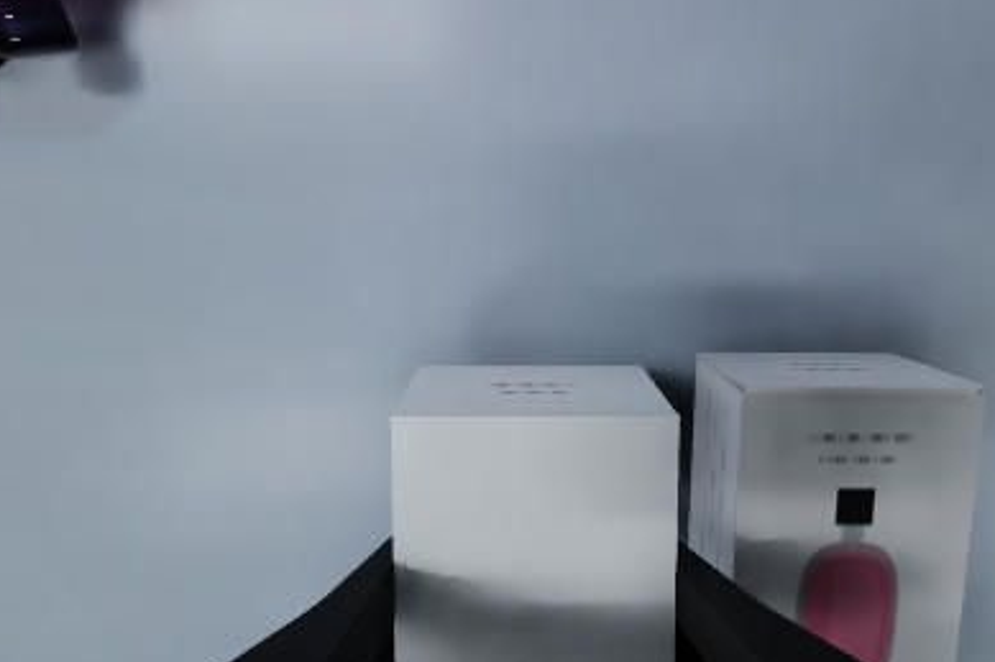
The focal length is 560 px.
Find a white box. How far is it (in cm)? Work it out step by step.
Pixel: (517, 635)
Edge pixels: (393, 561), (674, 561)
Size in the image = 674 - 393 = 281 px
Actual size ≈ 4.7 cm
Depth = focal length · actual size / size in the image = 560 · 4.7 / 281 = 9.4 cm
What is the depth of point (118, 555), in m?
0.14
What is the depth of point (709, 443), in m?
0.13
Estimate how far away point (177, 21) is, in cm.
12.8
